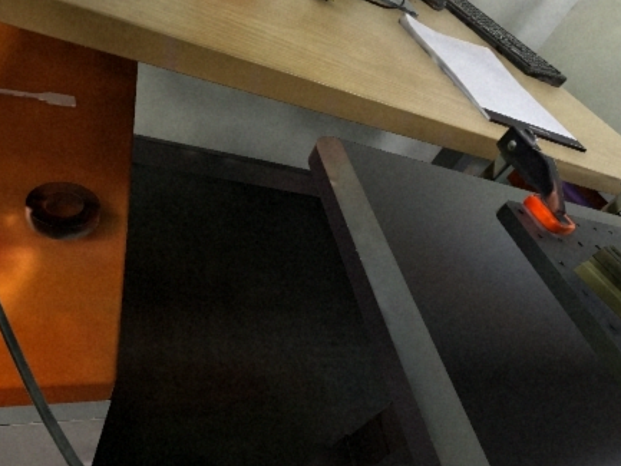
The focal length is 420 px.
The distance from the camera to the white plastic utensil at <58, 101> comes out to 54 cm.
Going straight from the surface at <537, 12> to the black keyboard at <486, 27> covers 45 cm.
In this image, the depth of the surface at <129, 81> is roughly 65 cm.
A string stretched from the surface at <155, 168> to the white plastic utensil at <58, 101> would measure 82 cm.
